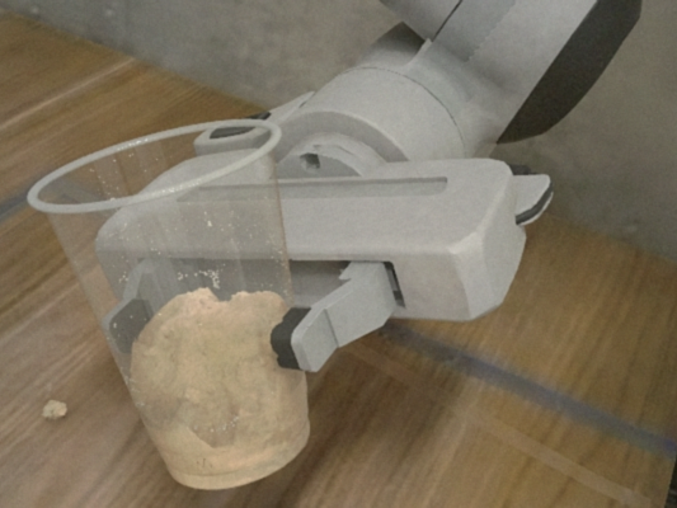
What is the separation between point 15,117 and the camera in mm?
799

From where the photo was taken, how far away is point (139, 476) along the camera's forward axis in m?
0.518

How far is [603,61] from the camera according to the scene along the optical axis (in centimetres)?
43.9

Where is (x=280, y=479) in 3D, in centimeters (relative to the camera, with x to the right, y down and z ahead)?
(-3.2, 12.5, 53.4)

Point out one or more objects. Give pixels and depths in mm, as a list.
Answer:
- clear cup (187, 217): 317 mm

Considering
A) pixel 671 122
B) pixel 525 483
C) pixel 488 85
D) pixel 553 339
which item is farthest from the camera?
pixel 671 122

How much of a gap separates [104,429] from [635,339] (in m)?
0.379

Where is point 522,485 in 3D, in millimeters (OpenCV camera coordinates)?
(107, 134, 562)

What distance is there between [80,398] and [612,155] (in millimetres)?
456

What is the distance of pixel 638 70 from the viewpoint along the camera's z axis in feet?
2.407

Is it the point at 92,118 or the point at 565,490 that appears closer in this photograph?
the point at 565,490

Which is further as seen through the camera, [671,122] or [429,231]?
[671,122]

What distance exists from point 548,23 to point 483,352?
0.286m

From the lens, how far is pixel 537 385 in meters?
0.636

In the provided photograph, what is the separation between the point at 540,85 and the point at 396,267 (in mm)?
133

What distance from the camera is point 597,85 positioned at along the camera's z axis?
29.60 inches

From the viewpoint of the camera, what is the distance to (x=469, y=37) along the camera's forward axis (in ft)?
1.443

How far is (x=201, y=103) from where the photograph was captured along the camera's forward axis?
87.4cm
